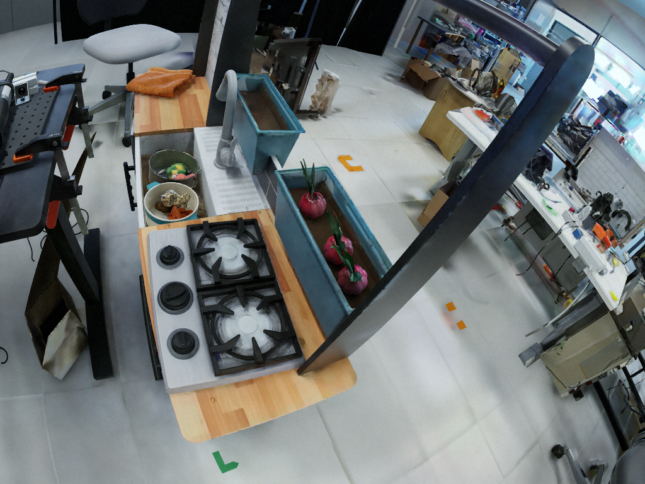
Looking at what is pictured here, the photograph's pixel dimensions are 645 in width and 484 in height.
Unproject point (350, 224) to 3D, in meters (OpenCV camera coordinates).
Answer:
(0.044, -0.027, 0.503)

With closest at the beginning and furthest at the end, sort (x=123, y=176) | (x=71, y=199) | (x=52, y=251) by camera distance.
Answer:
(x=71, y=199), (x=52, y=251), (x=123, y=176)

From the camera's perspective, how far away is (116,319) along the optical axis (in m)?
0.937

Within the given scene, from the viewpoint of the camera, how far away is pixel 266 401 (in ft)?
1.425

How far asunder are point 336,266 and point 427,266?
190mm

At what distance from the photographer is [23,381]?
665 millimetres

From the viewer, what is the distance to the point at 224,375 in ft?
1.400

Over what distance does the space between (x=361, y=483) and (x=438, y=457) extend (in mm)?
323

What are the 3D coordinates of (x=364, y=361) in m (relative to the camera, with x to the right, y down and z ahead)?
(0.156, 0.446, 1.141)

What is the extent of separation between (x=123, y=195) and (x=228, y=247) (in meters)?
1.041

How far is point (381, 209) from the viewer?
1.728 metres

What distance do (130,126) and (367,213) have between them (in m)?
1.357

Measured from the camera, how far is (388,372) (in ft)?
3.733

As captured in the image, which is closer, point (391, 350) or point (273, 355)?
point (273, 355)

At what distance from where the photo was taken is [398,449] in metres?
0.950

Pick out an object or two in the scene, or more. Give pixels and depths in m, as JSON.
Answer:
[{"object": "empty teal planter box", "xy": [276, 125], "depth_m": 0.661}, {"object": "faucet spout", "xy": [225, 94], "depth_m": 0.657}, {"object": "stove fixture", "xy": [199, 251], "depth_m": 0.517}, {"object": "red root vegetable", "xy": [309, 201], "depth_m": 0.480}]

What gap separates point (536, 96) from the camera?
14.1 cm

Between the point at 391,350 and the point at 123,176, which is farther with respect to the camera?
the point at 123,176
